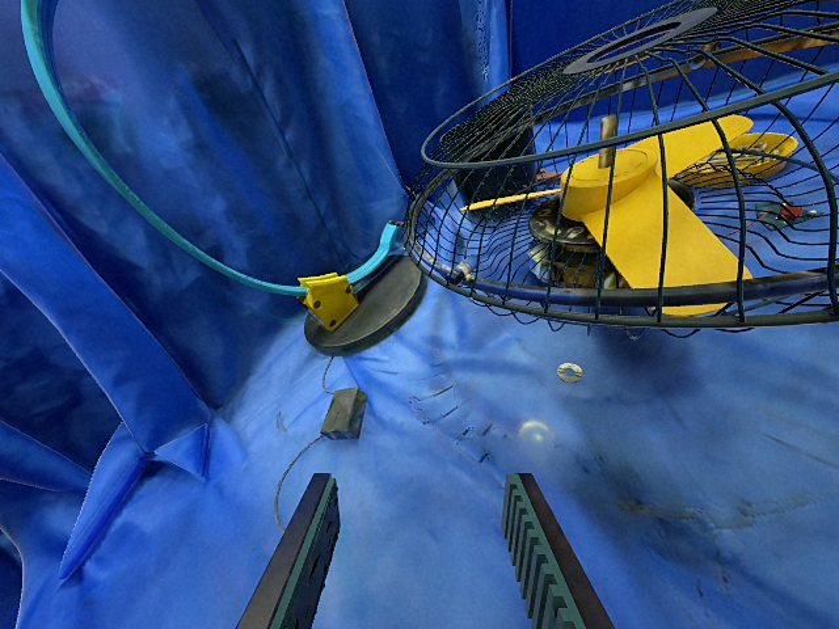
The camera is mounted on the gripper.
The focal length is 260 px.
* **gripper line to pixel (391, 237), vertical (wrist cam):** 10.2 cm up
* **the small rectangular box side relative to gripper (left/right):** left
* **side offset from the jaws to pixel (20, 589):** 30.5 cm to the left
* **planar TCP move to pixel (340, 325):** 9.4 cm to the left, then 0.1 cm up
* **wrist image vertical delta from the tool axis to pixel (20, 589):** 16.4 cm down
* **L/R offset from the gripper to pixel (391, 237):** 3.8 cm to the left
